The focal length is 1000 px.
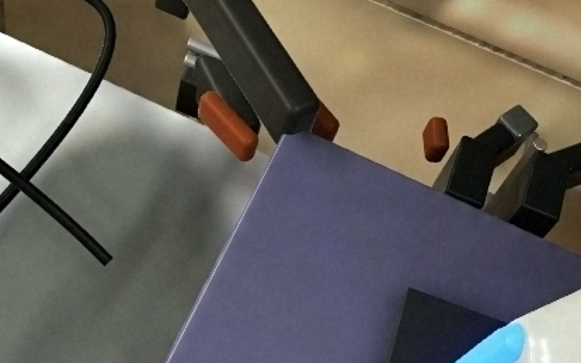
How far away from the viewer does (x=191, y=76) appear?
1.458 ft

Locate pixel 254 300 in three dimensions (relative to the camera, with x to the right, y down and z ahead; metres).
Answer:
(-0.011, 0.038, 0.319)

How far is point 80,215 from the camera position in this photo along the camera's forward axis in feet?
1.220

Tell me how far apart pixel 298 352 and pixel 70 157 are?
128 millimetres

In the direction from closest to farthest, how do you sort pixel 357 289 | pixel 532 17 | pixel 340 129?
pixel 357 289 < pixel 532 17 < pixel 340 129

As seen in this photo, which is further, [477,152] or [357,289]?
[477,152]

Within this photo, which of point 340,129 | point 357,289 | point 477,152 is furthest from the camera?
point 340,129

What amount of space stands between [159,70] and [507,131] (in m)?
0.550

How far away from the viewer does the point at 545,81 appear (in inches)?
29.73

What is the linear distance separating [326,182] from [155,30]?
0.554 m

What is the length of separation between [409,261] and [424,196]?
2.7 cm

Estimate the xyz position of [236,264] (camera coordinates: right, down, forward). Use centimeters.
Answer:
(-1.7, 2.7, 32.4)

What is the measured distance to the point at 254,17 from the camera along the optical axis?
36.0cm

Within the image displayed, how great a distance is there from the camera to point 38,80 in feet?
1.307

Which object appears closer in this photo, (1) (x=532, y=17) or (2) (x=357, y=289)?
(2) (x=357, y=289)

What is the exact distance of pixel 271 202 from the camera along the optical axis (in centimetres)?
33.8

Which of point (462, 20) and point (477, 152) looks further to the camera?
point (462, 20)

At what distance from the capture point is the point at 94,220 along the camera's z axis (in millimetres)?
372

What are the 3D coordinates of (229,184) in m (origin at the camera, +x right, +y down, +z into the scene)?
(-0.024, 0.001, 0.391)

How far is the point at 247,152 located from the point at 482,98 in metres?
0.474

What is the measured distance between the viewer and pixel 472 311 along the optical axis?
12.74 inches

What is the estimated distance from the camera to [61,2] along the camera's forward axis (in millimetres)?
883

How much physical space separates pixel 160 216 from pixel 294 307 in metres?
0.081
